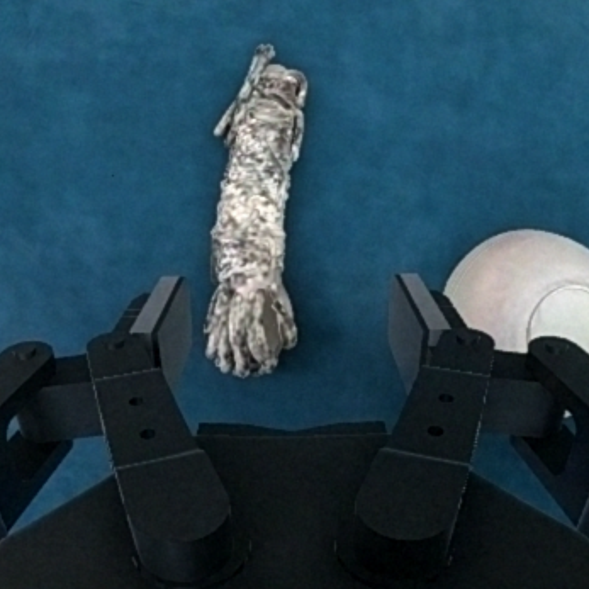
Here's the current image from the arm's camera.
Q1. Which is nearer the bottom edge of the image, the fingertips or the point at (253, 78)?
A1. the fingertips

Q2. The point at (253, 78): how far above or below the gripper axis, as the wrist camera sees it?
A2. up: 5.9 cm

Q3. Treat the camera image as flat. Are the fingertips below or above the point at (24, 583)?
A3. above

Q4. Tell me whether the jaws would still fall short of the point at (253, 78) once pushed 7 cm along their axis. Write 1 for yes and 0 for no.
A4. 1

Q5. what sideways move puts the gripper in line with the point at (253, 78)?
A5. left: 1.9 cm

